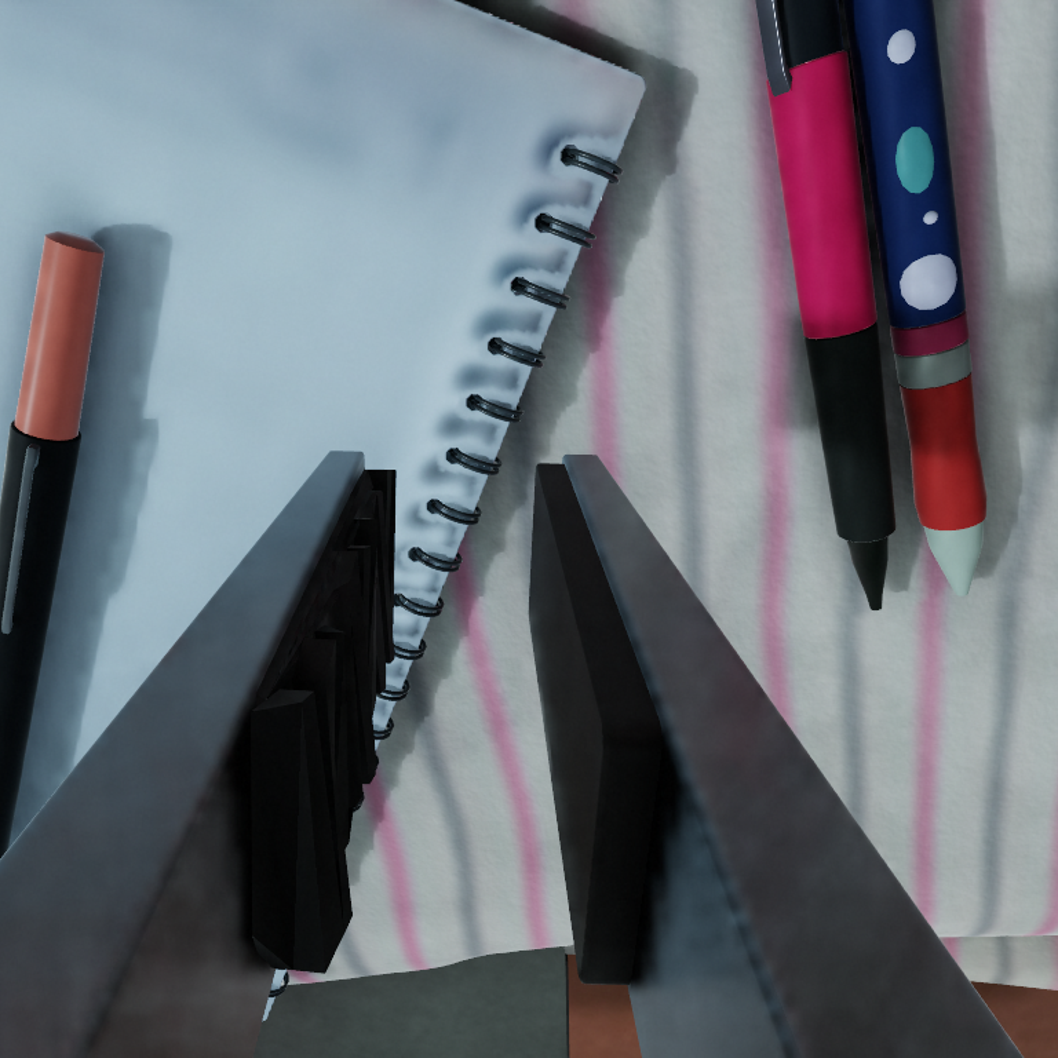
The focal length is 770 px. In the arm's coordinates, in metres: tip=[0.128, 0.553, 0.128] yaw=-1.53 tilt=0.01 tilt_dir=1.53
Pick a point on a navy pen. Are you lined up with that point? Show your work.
Navy pen: at (933, 280)
Where the gripper would land: (468, 433)
Error right in the picture: about 0.069 m
Error up in the picture: about 0.026 m
Picture right, in the arm's axes = (cos(yaw), sin(yaw)) = (cos(-1.53), sin(-1.53)) = (0.041, -0.999)
Picture up, in the arm's axes = (-sin(yaw), cos(yaw)) = (0.999, 0.041)
Move = error right * picture right + error up * picture up = 0.069 * (0.041, -0.999) + 0.026 * (0.999, 0.041) = (0.029, -0.068) m
New position = tip + move = (0.128, 0.553) + (0.029, -0.068) = (0.157, 0.485) m
Length of the move = sqrt(0.029^2 + (-0.068)^2) = 0.074 m
Lined up (within 0.02 m)? 0.074 >= 0.02, so no
